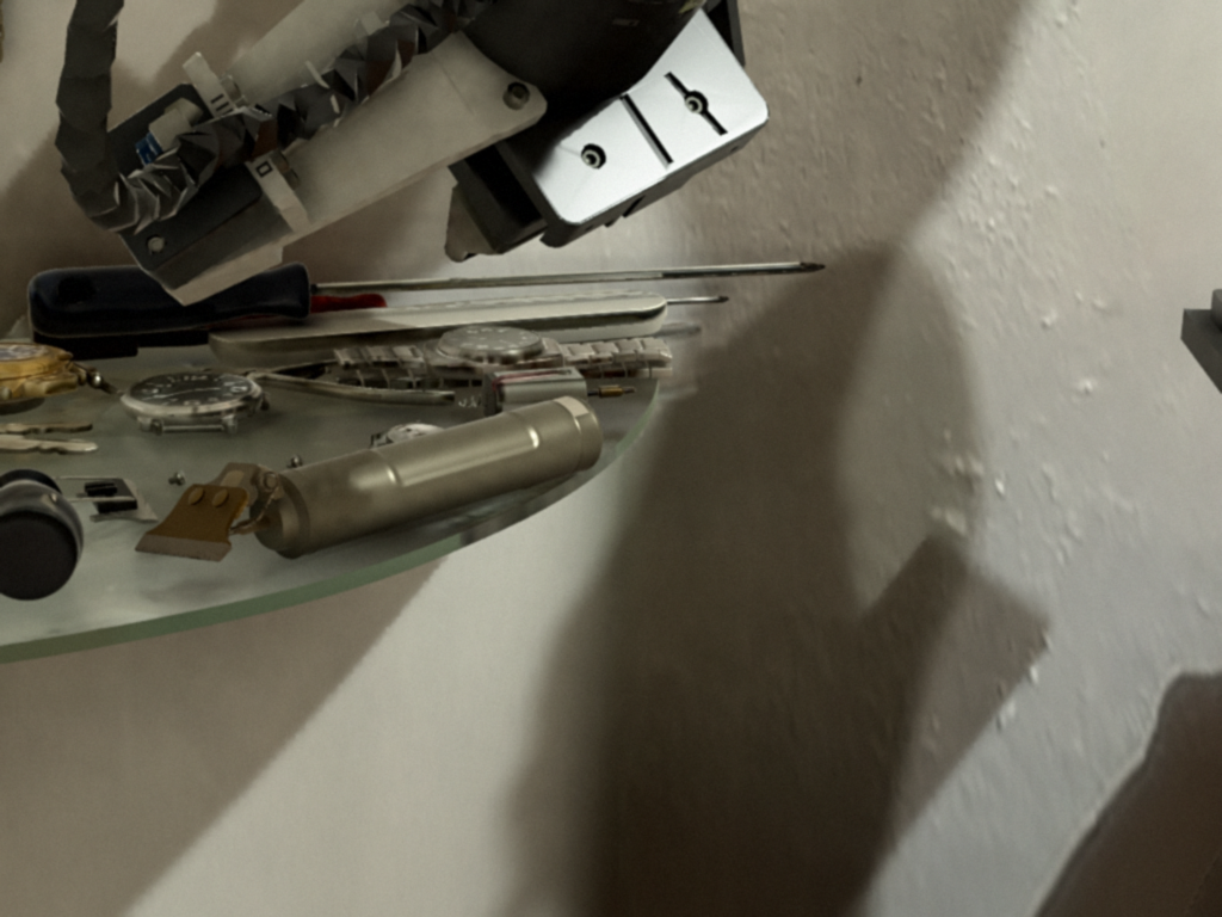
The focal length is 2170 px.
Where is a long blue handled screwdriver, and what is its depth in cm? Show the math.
Pixel: (127, 290)
Endpoints: (28, 304), (817, 263)
Size in pixels = sqrt((817 - 28)^2 + (304 - 263)^2) = 790 px
Physical size ≈ 28.9 cm
Distance = focal length * physical size / size in pixels = 2170 * 28.9 / 790 = 79.4 cm
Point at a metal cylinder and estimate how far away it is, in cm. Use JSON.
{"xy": [325, 504], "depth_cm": 57.1}
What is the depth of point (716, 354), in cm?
86.8
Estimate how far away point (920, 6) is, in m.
0.842
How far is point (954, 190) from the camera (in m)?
0.874
